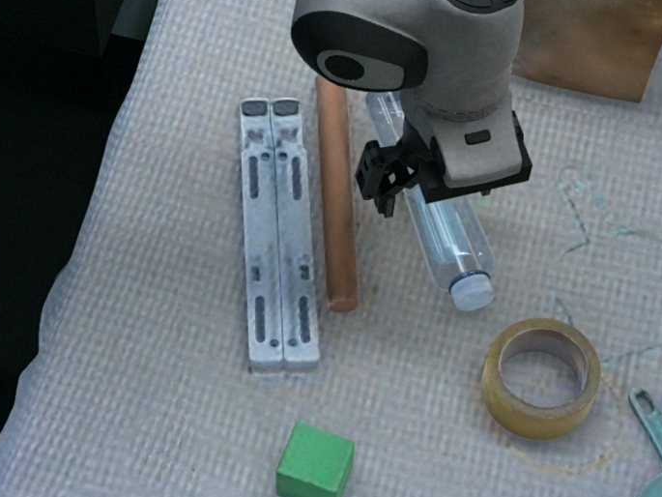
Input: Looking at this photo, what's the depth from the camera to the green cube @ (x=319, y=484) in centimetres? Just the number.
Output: 174
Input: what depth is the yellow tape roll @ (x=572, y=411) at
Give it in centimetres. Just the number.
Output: 179
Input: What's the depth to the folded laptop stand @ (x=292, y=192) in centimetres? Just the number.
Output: 192
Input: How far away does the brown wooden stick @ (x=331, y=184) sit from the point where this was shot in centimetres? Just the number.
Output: 191
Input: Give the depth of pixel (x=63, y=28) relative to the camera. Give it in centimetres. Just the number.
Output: 251
